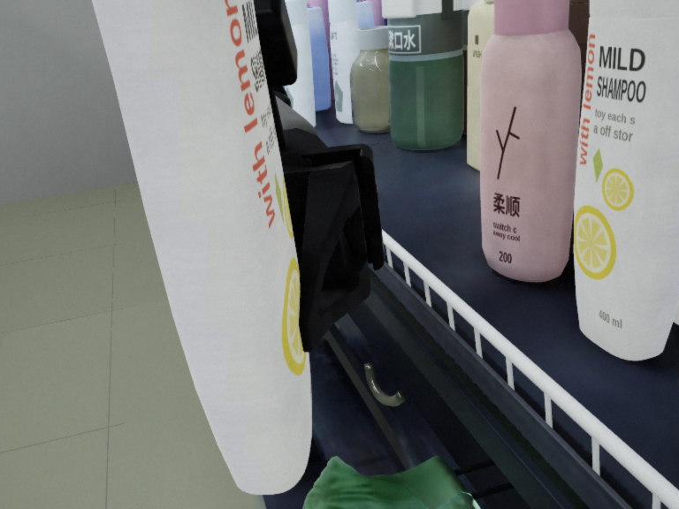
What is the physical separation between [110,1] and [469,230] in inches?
15.17

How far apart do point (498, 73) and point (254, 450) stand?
25.8cm

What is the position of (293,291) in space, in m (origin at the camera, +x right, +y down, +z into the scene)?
(-0.017, 0.013, 0.237)

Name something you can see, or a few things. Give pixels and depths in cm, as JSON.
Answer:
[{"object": "pink bottle", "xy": [530, 161], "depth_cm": 38.6}, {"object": "white bottle", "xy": [616, 194], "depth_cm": 30.4}, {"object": "green container", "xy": [439, 47], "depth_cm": 70.4}]

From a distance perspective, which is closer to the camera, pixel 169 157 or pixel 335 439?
pixel 169 157

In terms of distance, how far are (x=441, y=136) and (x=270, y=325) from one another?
56.5 centimetres

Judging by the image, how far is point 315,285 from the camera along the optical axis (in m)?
0.25

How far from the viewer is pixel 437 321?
0.36 metres

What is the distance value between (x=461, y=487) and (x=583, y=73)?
310 millimetres

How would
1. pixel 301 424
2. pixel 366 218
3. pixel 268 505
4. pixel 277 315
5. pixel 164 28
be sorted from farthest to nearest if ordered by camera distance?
pixel 268 505 → pixel 366 218 → pixel 301 424 → pixel 277 315 → pixel 164 28

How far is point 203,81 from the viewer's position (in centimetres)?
17.9

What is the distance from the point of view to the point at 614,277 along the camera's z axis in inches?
12.53

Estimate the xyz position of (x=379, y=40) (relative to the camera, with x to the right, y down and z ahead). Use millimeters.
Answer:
(50, -268, 820)

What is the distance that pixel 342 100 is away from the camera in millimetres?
920

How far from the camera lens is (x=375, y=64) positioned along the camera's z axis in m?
0.82

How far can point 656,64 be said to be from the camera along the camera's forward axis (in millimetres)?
274

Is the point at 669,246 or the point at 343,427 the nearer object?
the point at 669,246

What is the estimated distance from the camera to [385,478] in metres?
0.51
